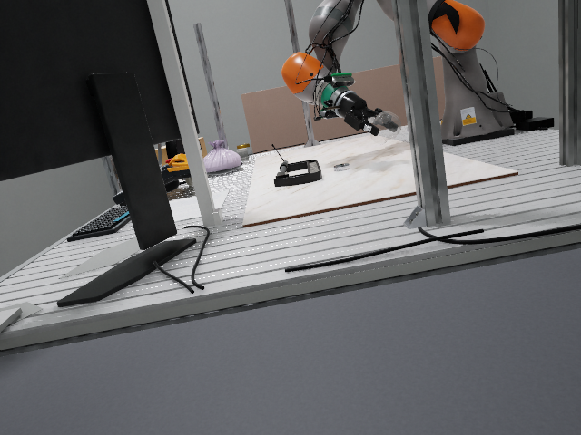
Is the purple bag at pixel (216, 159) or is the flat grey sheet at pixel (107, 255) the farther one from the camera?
The farther one is the purple bag.

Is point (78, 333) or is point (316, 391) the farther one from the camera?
The farther one is point (78, 333).

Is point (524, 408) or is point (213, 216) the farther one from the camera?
The farther one is point (213, 216).

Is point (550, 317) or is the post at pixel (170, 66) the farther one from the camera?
The farther one is the post at pixel (170, 66).

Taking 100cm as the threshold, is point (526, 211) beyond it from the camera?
no

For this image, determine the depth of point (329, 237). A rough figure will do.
The camera is 71cm from point (329, 237).

